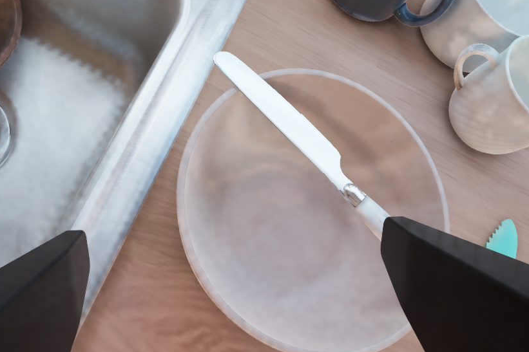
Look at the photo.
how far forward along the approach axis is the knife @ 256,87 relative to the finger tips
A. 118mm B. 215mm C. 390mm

B

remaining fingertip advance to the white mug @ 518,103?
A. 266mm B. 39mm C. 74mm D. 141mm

A

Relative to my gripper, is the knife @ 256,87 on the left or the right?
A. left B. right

B

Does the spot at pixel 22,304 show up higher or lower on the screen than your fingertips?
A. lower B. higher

A

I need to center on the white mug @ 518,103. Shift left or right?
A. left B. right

B

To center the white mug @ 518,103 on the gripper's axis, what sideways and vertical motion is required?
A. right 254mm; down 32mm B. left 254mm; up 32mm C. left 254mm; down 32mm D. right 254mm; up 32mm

A

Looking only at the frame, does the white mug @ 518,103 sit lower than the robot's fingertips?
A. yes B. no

B

